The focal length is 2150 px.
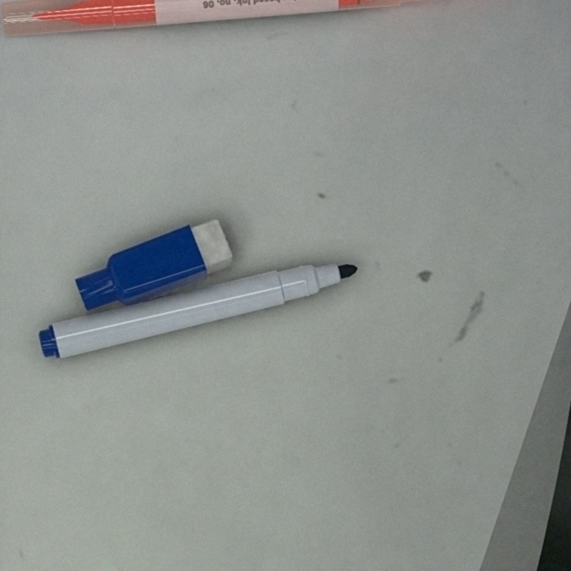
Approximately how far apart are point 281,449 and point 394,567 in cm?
4.3

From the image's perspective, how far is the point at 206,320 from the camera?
567 mm

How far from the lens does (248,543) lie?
0.56 metres

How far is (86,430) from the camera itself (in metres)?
0.56

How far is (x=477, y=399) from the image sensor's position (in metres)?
0.57

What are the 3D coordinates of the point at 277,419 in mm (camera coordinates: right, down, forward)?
(-2, 35, 567)

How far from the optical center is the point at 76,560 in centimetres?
55.6

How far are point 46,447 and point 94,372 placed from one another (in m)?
0.02

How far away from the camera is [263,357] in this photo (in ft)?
1.87

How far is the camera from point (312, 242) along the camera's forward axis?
579 mm

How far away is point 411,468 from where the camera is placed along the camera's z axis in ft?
1.85

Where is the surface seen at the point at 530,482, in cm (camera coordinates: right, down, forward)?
(2.3, 1.8, 19.8)

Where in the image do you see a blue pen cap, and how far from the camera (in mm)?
(151,259), 562 mm

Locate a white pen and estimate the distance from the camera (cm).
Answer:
[279,289], 56.6 cm

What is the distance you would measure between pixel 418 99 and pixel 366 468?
0.10m
